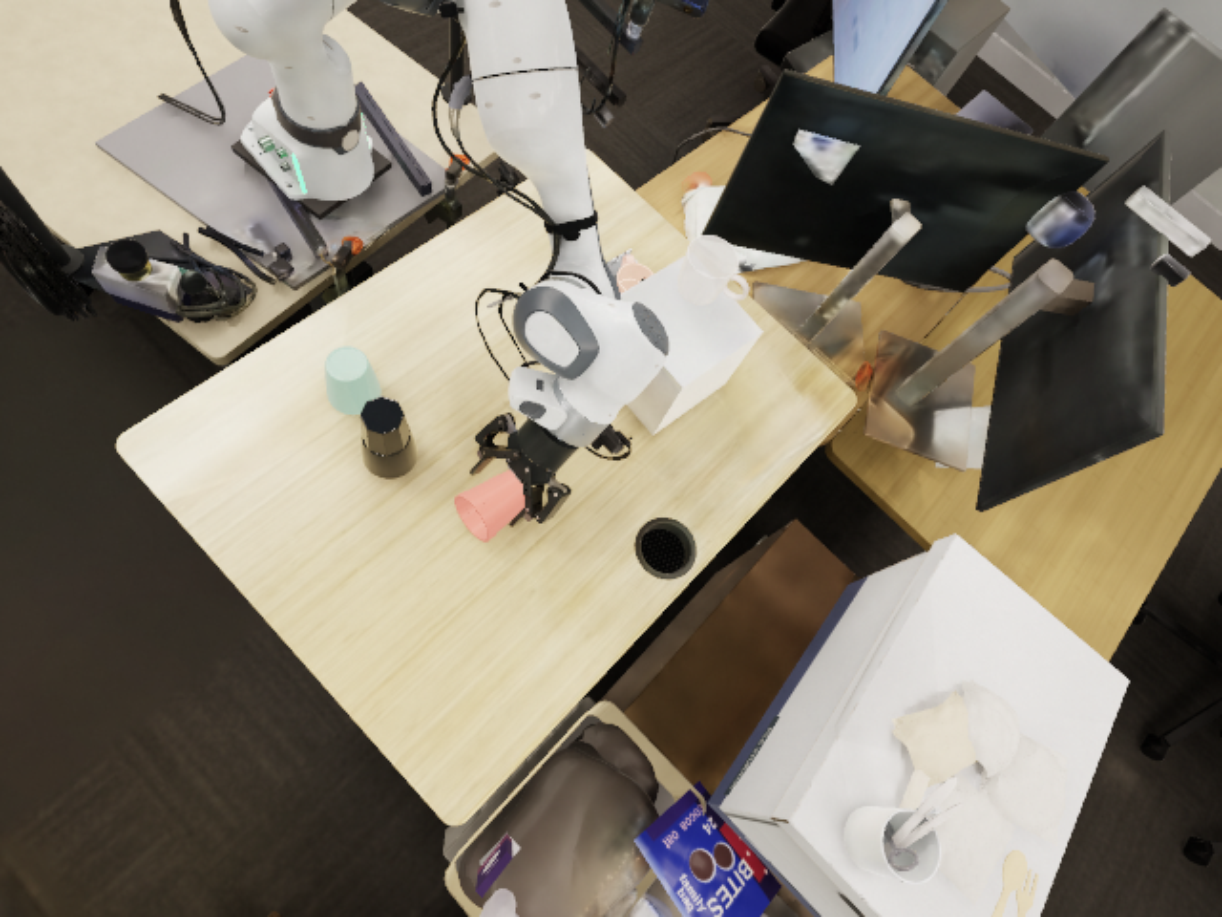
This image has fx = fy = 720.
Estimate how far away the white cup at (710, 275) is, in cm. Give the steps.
Physical size ≈ 8.8 cm
Edges: (705, 235), (714, 299)
Size in pixels = sqrt((714 - 705)^2 + (299 - 235)^2) = 65 px
Depth = focal length * physical size / size in pixels = 720 * 8.8 / 65 = 97.5 cm
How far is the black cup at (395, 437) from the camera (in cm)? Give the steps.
Physical size ≈ 7.0 cm
Edges: (361, 437), (414, 437)
Size in pixels = 414 - 361 = 53 px
Depth = focal length * physical size / size in pixels = 720 * 7.0 / 53 = 95.1 cm
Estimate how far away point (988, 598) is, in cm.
100.7
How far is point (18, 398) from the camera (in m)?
1.817
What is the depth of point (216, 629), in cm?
171.0
